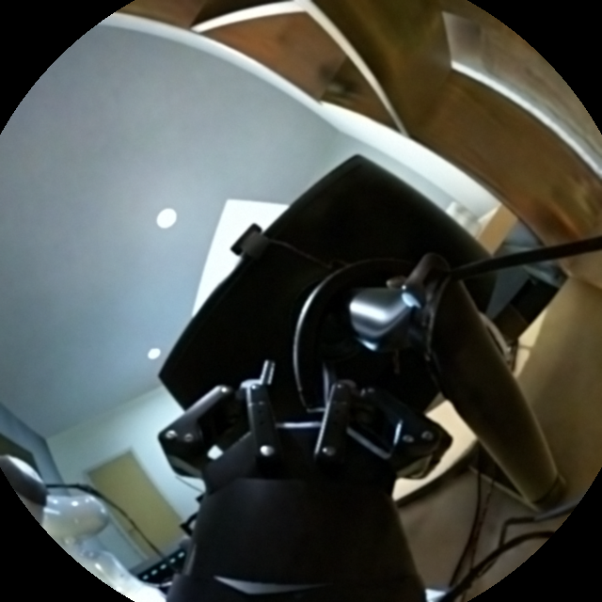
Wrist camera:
Taking depth into account, the spot at (235, 334) and the spot at (414, 317) are 315 millimeters apart.
Taking depth into account, the spot at (261, 250) and the spot at (388, 427) are 347 millimeters apart.
Taking depth into account, the spot at (315, 407) and the spot at (401, 210) are 355 millimeters apart.
